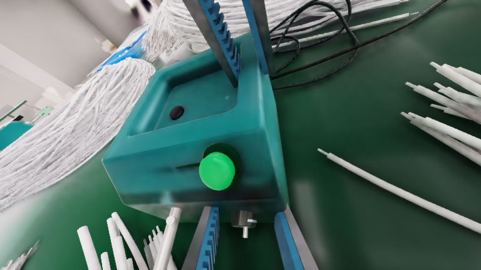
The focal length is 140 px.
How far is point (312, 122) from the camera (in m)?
0.121
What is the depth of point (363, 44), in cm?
13.5
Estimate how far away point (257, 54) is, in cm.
8.5
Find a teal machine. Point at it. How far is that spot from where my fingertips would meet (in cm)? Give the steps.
Where the fingertips would meet: at (246, 216), depth ~ 8.2 cm
Teal machine: at (203, 160), depth ~ 5.6 cm
Forward = object depth - fingertip depth = 5.6 - 8.2 = -2.6 cm
Right of the fingertips ~ -1.8 cm
Down from the fingertips ~ -3.7 cm
Total distance = sqrt(forward**2 + right**2 + down**2) = sqrt((-2.6)**2 + (-1.8)**2 + (-3.7)**2) = 4.9 cm
